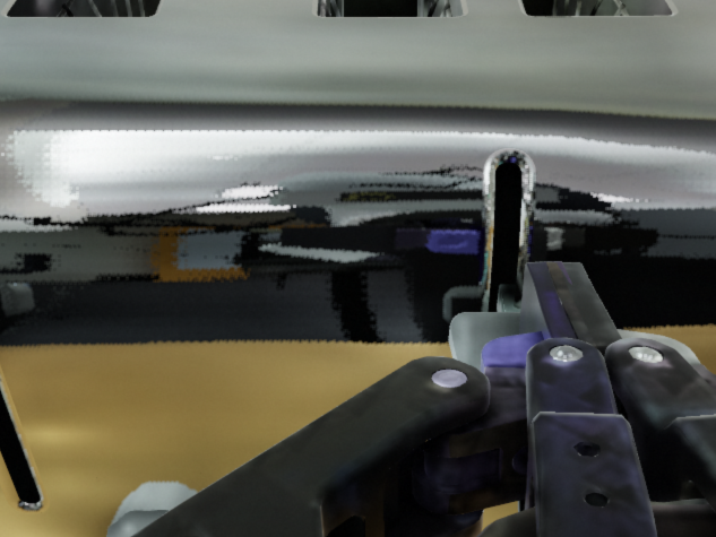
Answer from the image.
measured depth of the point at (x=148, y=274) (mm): 184
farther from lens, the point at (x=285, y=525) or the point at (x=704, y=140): point at (x=704, y=140)
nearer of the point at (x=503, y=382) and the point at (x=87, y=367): point at (x=503, y=382)
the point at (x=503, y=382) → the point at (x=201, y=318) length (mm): 84
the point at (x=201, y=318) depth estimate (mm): 189
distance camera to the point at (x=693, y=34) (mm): 194
